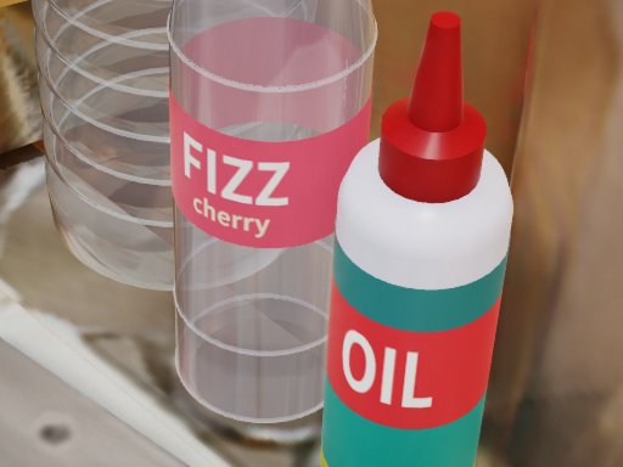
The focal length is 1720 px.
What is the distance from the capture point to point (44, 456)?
42.0 centimetres

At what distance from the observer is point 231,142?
377 millimetres

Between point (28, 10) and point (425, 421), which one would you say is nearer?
point (425, 421)

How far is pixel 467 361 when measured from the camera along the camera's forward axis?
38.3 centimetres

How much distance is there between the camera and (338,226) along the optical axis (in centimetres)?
37.2

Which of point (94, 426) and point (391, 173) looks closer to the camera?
point (391, 173)

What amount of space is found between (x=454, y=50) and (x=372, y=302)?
0.061 metres

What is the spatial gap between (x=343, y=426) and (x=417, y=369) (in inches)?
1.28

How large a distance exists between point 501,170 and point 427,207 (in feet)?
0.075

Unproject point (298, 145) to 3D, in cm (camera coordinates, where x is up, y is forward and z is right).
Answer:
(1.9, 37.7, -0.3)

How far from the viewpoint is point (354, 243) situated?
14.37 inches

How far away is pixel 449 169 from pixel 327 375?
74 mm

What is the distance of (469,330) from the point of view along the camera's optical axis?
376mm

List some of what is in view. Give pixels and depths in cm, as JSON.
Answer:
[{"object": "squeeze bottle", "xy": [413, 335], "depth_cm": 37.2}]

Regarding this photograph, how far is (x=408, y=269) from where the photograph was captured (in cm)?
36.0

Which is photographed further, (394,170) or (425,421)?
(425,421)

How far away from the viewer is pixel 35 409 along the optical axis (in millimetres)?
431

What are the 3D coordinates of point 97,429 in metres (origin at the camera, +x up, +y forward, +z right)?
(-0.049, 0.427, -0.053)
